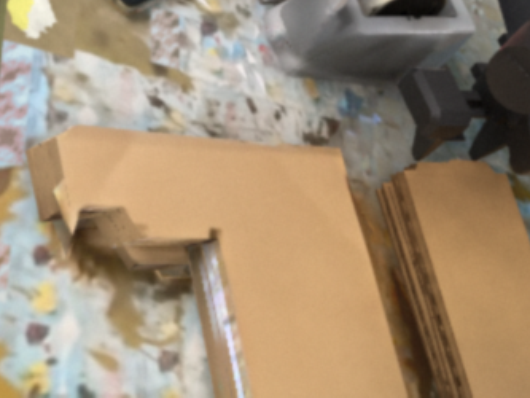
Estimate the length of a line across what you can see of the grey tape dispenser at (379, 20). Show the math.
Physical size ~ 20.6 cm
Opposite edges: (264, 25), (469, 17)
Size in pixels = sqrt((469 - 264)**2 + (25 - 17)**2) = 205 px
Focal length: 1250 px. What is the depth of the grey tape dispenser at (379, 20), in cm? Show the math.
Distance from the camera = focal length * physical size / size in pixels = 1250 * 20.6 / 205 = 125.6 cm
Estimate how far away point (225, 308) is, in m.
0.967
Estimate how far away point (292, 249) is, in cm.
102.0
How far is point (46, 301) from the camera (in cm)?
93.0
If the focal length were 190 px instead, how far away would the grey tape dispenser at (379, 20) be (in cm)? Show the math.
Distance from the camera = focal length * physical size / size in pixels = 190 * 20.6 / 205 = 19.1 cm
